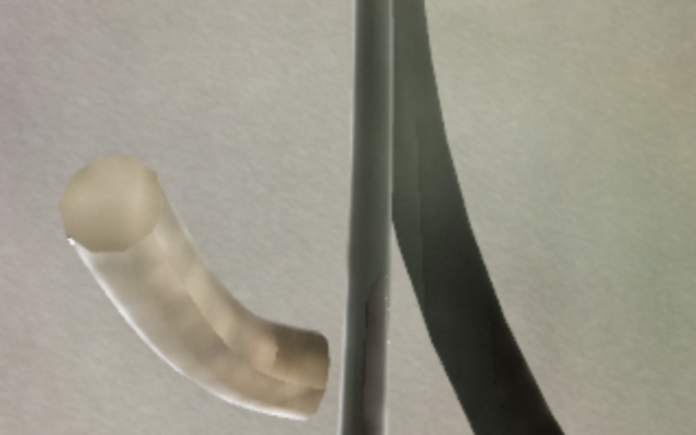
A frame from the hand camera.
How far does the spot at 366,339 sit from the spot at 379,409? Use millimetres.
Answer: About 10 mm
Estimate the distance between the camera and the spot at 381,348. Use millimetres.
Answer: About 202 mm
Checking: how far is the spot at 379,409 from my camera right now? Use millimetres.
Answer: About 194 mm
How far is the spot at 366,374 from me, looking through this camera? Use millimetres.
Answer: About 196 mm
